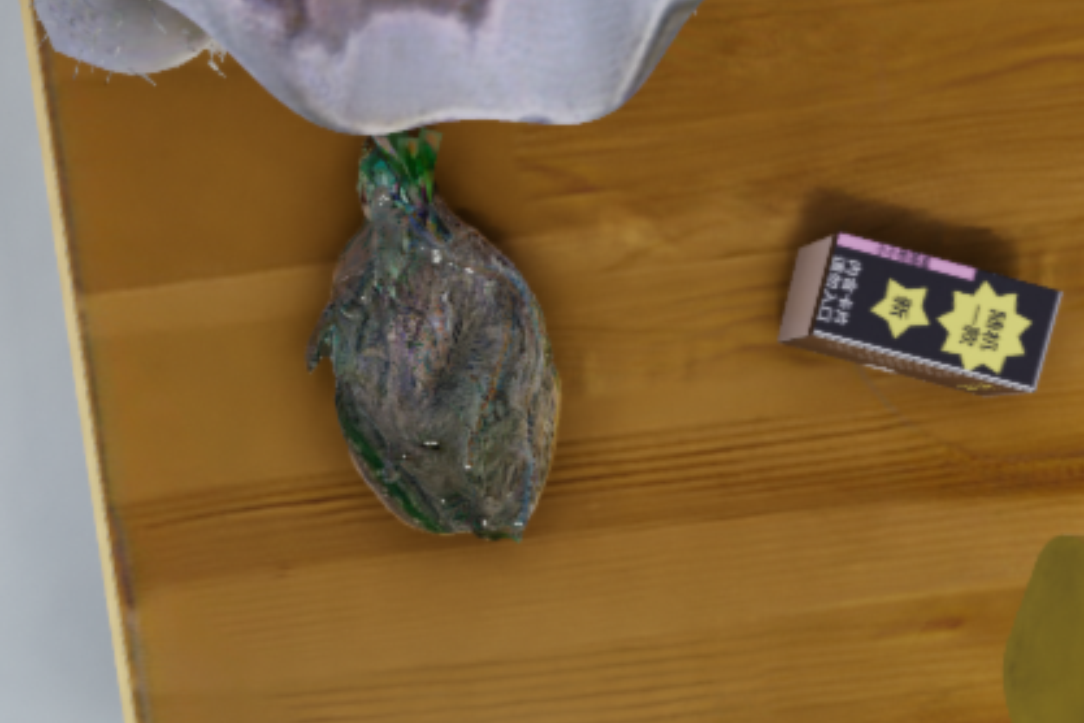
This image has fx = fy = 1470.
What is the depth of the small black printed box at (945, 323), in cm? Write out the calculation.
Physical size ≈ 5.3 cm
Edge pixels: (790, 282), (1047, 350)
Apparent size = sqrt((1047 - 790)^2 + (350 - 282)^2) = 266 px
Distance from the camera = focal length * physical size / apparent size = 1470 * 5.3 / 266 = 29.3 cm
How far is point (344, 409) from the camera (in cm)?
30.9
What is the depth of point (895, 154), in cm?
32.4
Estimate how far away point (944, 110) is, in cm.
32.4
